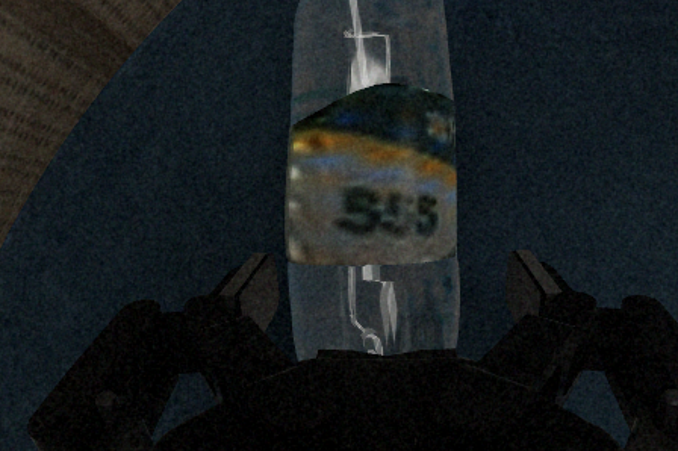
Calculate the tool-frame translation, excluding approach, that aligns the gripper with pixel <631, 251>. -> 5.0 inches to the right, 0.5 inches down
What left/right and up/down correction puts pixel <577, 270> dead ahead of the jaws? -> 3.7 inches to the right, 0.8 inches down
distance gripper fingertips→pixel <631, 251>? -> 5.3 inches
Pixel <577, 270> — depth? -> 7.7 inches
